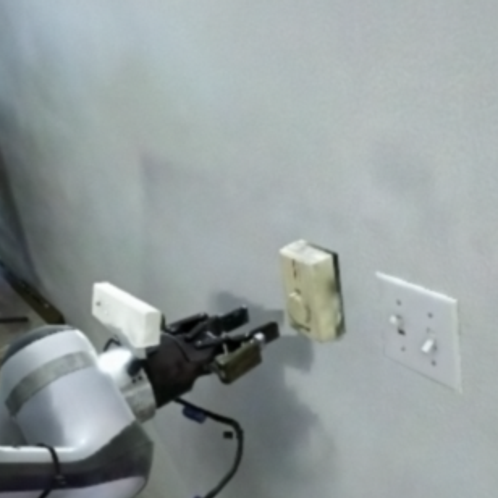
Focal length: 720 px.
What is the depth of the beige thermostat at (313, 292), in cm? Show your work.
True span ≈ 12.9 cm
Opposite edges: (306, 241), (320, 342)
Span in pixels = √((320 - 306)² + (342 - 241)²) = 102 px
Depth = focal length × true span / span in pixels = 720 × 12.9 / 102 = 91.1 cm
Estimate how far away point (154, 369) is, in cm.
78.3
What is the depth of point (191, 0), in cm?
96.8
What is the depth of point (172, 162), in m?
1.183
